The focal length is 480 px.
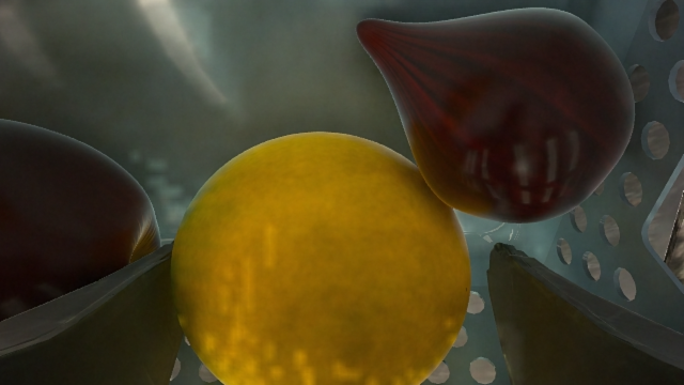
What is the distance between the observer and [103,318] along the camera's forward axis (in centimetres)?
9.5

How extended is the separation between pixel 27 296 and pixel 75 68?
0.064 metres

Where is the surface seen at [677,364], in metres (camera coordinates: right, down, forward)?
(0.046, 0.024, 0.066)

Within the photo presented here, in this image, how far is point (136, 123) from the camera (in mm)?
144

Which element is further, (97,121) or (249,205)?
(97,121)

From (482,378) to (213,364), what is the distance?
0.187 m

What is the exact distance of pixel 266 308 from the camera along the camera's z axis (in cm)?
9.5

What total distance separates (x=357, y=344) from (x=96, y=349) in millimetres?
51

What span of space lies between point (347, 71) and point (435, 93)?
0.039 metres

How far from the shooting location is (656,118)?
0.336 feet

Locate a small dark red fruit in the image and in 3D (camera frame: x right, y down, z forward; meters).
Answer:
(546, 87), at (0.037, -0.019, 0.087)

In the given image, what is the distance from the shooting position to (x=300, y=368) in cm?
9.7

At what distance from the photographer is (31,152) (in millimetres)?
118

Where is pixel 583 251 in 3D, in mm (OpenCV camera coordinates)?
(68, 17, 137)

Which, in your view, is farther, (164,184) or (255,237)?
(164,184)

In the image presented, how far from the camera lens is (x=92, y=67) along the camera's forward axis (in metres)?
0.132

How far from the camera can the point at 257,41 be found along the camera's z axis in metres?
0.125

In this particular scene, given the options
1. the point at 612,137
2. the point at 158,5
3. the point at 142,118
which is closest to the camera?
the point at 612,137
